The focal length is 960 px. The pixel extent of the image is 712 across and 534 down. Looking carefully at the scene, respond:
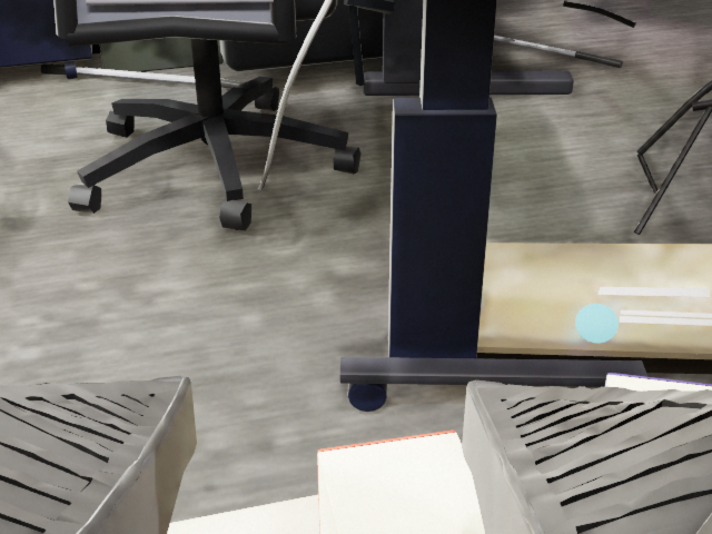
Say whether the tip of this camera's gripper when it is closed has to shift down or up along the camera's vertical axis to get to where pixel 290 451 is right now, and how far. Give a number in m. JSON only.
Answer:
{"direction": "down", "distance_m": 0.271}

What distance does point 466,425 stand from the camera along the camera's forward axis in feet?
0.492

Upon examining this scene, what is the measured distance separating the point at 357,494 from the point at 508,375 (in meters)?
1.348

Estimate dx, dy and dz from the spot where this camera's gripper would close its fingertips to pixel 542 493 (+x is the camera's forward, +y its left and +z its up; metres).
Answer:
(-0.045, -0.024, -0.009)

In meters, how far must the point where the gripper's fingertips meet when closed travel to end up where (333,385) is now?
1.476

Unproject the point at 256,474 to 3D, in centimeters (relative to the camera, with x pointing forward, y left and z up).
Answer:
(143.8, 15.0, -31.3)

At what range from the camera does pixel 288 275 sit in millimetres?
1895

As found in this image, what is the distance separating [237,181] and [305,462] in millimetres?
751

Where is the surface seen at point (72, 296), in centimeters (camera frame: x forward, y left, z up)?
(183.5, 54.6, -5.7)

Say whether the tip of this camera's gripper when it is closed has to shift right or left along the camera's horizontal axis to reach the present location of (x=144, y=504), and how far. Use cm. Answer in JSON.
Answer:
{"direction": "left", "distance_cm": 2.1}

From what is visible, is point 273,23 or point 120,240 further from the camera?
point 120,240

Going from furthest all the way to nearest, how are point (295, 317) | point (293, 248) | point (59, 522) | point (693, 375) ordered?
point (293, 248)
point (295, 317)
point (693, 375)
point (59, 522)

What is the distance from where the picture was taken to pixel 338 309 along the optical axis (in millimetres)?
1796

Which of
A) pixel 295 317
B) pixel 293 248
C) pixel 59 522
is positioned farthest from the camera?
pixel 293 248

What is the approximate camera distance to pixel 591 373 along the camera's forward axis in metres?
1.505

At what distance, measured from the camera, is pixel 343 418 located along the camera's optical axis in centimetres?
154.2

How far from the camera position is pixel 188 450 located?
0.147 metres

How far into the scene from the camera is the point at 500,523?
0.380 ft

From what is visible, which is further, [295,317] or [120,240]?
[120,240]

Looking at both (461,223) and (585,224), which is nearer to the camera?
(461,223)

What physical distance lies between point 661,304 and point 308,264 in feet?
2.245

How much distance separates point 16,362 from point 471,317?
2.617ft

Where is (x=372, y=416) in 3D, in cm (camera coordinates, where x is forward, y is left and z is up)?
(154.7, -2.6, -24.2)

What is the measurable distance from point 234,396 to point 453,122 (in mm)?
597

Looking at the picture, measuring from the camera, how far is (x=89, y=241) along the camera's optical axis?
6.575ft

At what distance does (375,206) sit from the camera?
2129 millimetres

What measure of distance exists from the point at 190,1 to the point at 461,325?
31.35 inches
